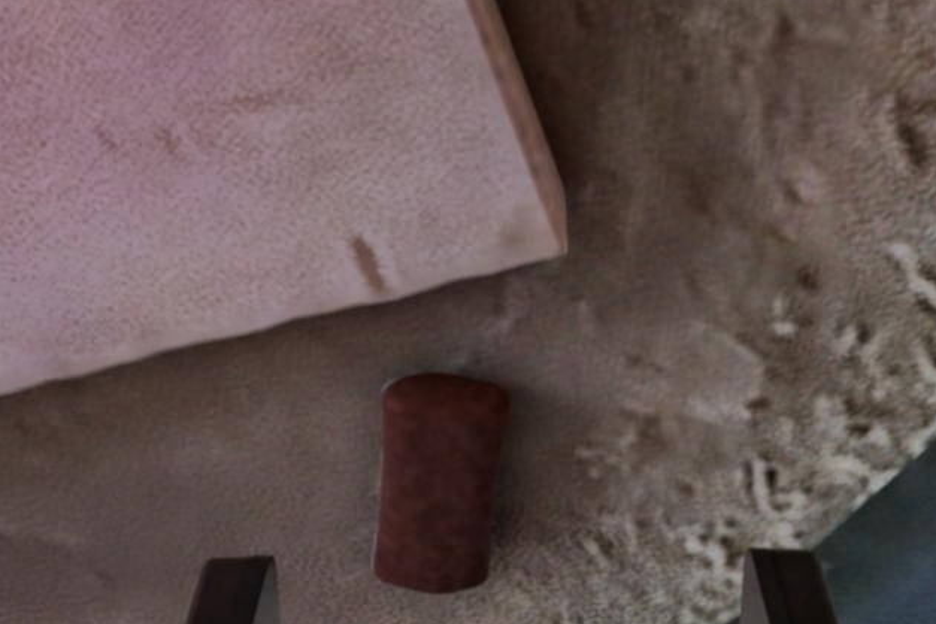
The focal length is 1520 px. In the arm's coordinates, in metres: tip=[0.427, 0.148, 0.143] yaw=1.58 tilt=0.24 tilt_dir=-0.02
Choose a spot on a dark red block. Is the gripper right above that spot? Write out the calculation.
Dark red block: at (439, 439)
Spot straight below the gripper: (513, 266)
Error right in the picture ≈ -0.011 m
Error up in the picture ≈ -0.036 m
Picture right, in the arm's axes = (cos(yaw), sin(yaw)) = (cos(1.58), sin(1.58)) = (-0.009, 1.000)
Picture up, in the arm's axes = (-sin(yaw), cos(yaw)) = (-1.000, -0.009)
Move = error right * picture right + error up * picture up = -0.011 * (-0.009, 1.000) + (-0.036) * (-1.000, -0.009) = (0.036, -0.011) m
Goal = tip + move = (0.427, 0.148) + (0.036, -0.011) = (0.463, 0.137) m
Distance to move = sqrt(0.036^2 + (-0.011)^2) = 0.038 m
Lined up (within 0.02 m)? 0.038 >= 0.02, so no
